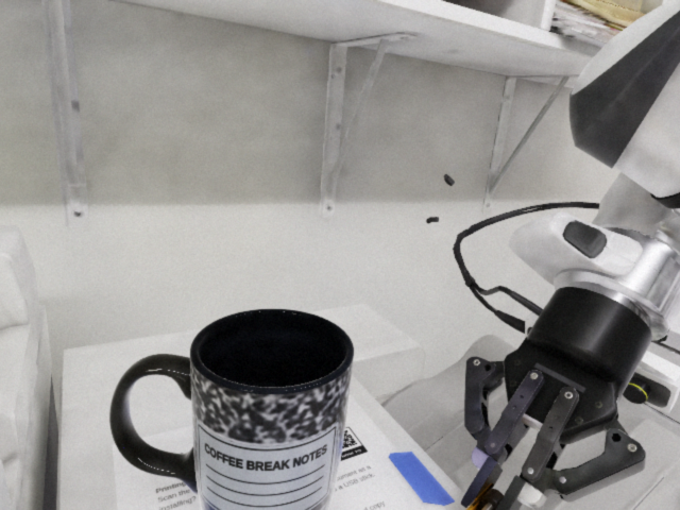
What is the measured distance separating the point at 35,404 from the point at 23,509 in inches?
4.77

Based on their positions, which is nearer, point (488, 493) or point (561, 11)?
point (488, 493)

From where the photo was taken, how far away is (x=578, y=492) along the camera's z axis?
282 millimetres

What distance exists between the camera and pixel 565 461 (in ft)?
1.50

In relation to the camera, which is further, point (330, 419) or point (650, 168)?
point (650, 168)

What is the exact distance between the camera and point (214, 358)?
0.27 meters

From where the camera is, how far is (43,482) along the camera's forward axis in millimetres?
419

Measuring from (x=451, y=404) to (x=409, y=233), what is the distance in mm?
452

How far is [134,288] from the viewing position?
2.356 ft

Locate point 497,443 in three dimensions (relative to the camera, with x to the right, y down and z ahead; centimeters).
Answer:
(11.1, 13.3, 31.4)

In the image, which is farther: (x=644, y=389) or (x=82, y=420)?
(x=82, y=420)

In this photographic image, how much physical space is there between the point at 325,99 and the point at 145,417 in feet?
1.83

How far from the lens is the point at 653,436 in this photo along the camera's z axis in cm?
43.9

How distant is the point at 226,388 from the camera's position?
213 mm

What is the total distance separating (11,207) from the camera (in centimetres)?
61.4

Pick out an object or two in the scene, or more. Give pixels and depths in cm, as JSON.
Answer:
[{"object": "black patterned mug", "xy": [282, 454], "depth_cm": 22.3}]

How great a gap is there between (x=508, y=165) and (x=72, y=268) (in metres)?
0.83

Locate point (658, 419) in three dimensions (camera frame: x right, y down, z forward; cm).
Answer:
(78.1, 40.3, 107.7)
